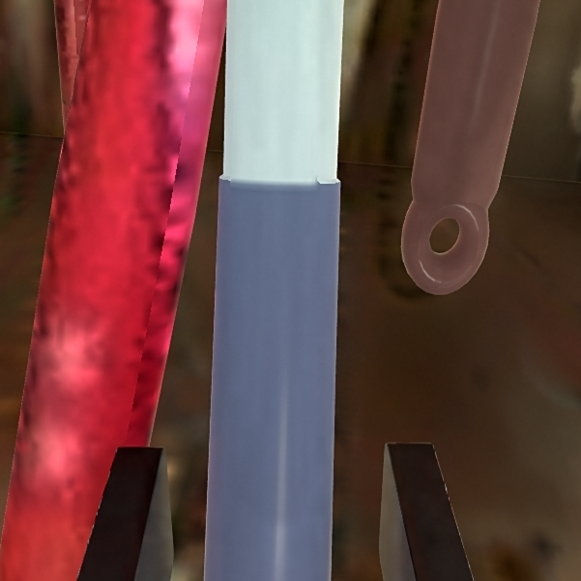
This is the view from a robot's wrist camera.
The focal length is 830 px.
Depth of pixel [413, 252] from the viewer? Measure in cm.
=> 19.9 centimeters
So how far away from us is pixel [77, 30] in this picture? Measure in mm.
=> 253 millimeters
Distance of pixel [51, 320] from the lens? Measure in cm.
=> 12.3 centimeters
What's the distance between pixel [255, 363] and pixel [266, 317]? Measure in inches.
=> 0.3 inches
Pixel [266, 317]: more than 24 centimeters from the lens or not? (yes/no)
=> no
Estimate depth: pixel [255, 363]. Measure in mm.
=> 117 millimeters
